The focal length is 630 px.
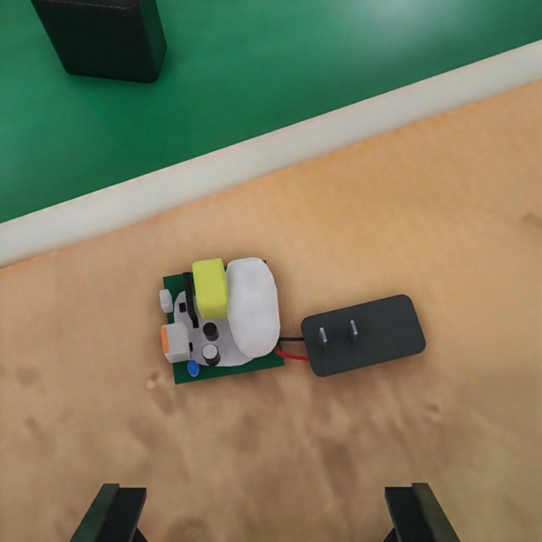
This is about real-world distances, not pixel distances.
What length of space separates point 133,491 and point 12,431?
11.2 centimetres

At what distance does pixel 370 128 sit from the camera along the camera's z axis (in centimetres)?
31.2

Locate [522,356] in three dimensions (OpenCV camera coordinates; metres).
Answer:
(0.106, 0.036, 0.266)

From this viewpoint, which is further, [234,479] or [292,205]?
[292,205]

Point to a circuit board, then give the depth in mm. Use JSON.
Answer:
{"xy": [200, 308], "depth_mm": 253}

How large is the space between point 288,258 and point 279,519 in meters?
0.11

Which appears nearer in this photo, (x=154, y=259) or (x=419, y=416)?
(x=419, y=416)

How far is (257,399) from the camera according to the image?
0.858 ft

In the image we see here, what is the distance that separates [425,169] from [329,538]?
0.552ft

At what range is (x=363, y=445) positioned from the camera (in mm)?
254

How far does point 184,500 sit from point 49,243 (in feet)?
0.43

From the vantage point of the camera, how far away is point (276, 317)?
25.5 centimetres

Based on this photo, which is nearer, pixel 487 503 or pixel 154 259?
pixel 487 503

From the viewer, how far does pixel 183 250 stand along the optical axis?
11.28 inches

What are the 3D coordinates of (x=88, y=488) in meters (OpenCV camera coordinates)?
(-0.072, 0.086, 0.250)

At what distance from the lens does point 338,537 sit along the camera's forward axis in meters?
0.24

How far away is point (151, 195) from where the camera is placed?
0.988 ft

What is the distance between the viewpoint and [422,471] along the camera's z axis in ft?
0.82
